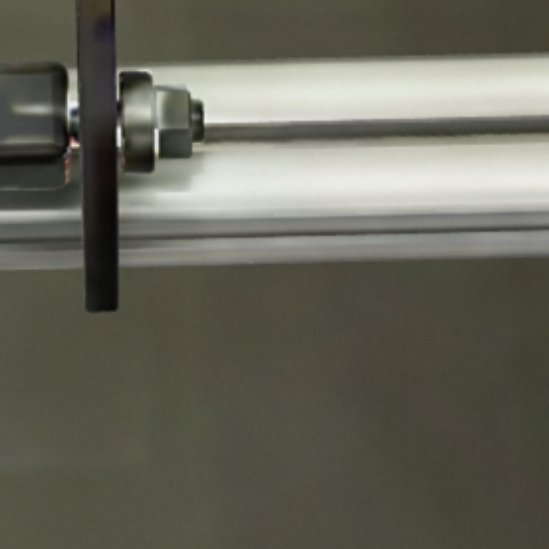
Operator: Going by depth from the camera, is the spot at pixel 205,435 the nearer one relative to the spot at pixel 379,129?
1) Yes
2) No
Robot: 2
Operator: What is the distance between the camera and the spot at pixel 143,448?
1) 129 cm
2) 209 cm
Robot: 2
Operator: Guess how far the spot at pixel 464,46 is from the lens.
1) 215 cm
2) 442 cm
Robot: 1
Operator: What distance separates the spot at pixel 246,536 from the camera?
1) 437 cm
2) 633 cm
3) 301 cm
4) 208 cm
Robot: 4
